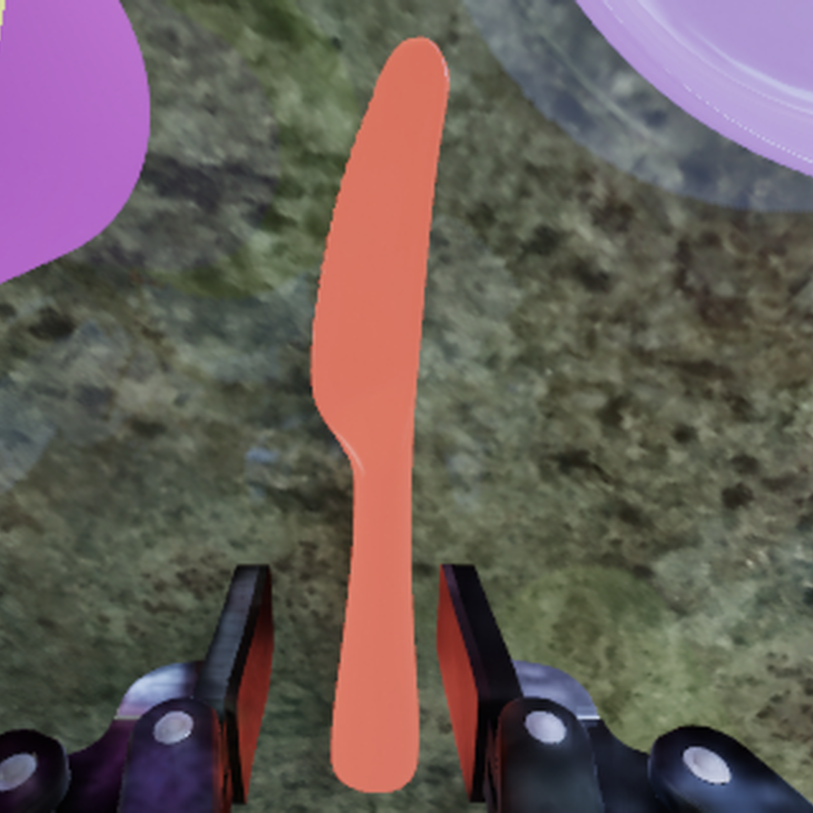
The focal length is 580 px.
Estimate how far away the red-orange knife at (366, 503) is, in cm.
13.1
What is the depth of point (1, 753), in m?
0.075
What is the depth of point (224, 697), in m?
0.087
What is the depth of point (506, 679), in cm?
9.0
